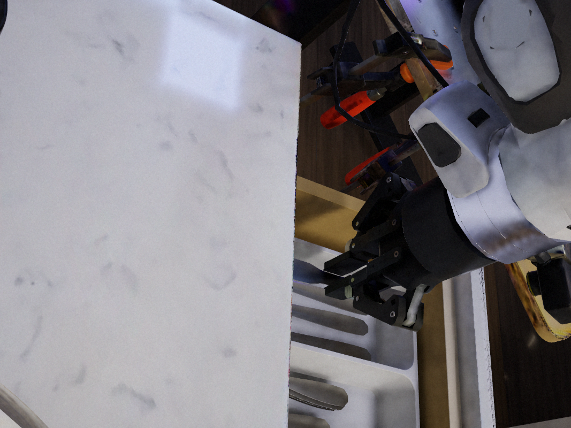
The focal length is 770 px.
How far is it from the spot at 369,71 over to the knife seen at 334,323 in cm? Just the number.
148.2
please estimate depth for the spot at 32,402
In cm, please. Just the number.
39.6
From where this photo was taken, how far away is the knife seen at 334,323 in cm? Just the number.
75.0
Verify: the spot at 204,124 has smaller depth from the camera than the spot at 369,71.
Yes.
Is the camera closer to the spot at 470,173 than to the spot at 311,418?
Yes.
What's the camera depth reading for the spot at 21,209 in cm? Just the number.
42.9
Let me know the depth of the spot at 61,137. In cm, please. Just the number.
46.0
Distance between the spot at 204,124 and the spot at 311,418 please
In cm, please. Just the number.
29.8
